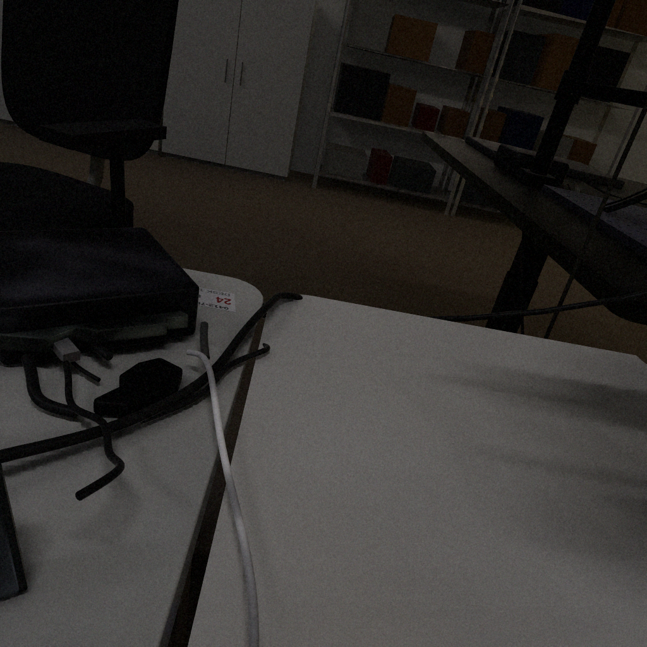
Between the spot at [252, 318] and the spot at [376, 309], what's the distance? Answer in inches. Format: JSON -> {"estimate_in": 4.9}
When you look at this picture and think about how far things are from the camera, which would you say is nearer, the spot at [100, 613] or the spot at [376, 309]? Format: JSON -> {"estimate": "spot at [100, 613]"}
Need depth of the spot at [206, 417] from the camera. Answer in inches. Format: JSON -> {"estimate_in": 10.9}
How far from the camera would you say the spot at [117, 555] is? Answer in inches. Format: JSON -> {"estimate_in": 7.8}
